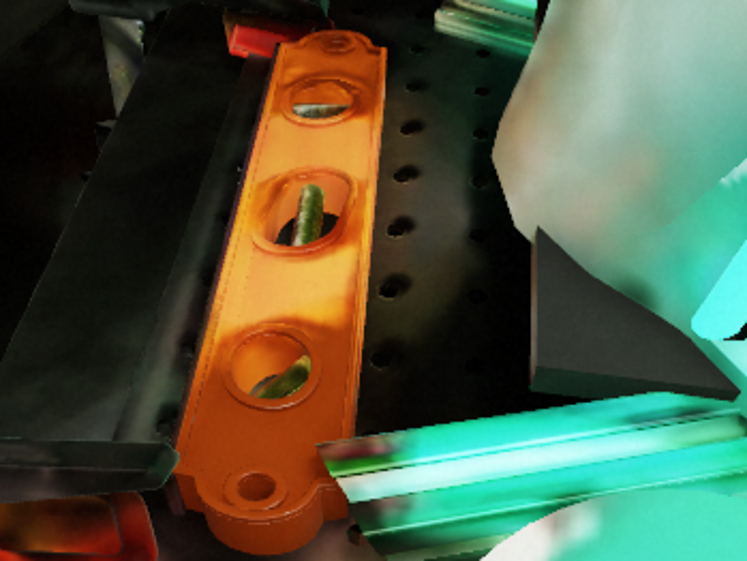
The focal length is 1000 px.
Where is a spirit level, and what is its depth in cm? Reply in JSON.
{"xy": [266, 461], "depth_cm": 21.9}
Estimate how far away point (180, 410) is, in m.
0.23
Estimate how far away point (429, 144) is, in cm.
33.6
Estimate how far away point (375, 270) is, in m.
0.29
